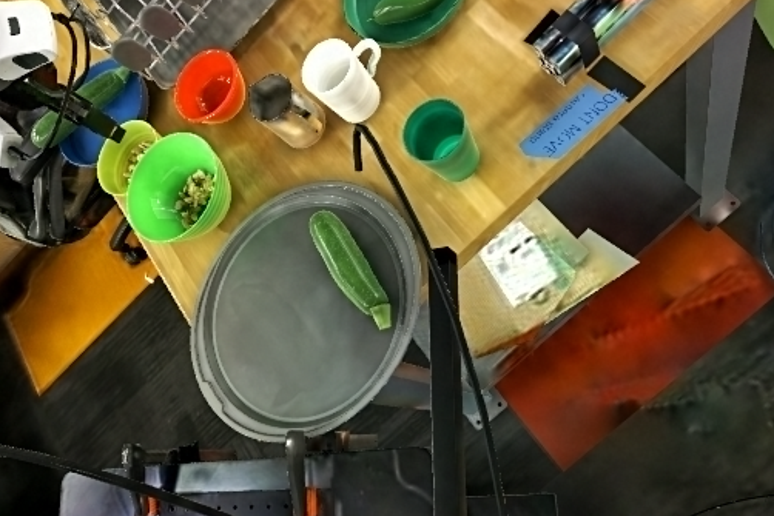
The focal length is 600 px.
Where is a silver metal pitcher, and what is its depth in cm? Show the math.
Pixel: (298, 113)
Opposite edges: (269, 129), (301, 92)
Size in the image = √((301 − 269)² + (129 − 92)²) = 49 px
True size ≈ 6.2 cm
Depth = focal length × true size / size in the image = 600 × 6.2 / 49 = 75.9 cm
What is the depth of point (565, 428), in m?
1.386
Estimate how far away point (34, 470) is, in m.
1.982
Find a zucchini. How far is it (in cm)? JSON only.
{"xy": [352, 268], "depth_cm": 72.3}
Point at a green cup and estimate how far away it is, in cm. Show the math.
Pixel: (435, 148)
Opposite edges: (420, 104), (459, 181)
Size in the image = √((459 − 420)² + (181 − 104)²) = 86 px
True size ≈ 9.9 cm
Depth = focal length × true size / size in the image = 600 × 9.9 / 86 = 69.1 cm
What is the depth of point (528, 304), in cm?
120.0
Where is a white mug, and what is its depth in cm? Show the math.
Pixel: (358, 100)
Opposite edges: (341, 40), (341, 116)
Size in the image = 116 − 40 = 76 px
True size ≈ 9.1 cm
Depth = focal length × true size / size in the image = 600 × 9.1 / 76 = 71.8 cm
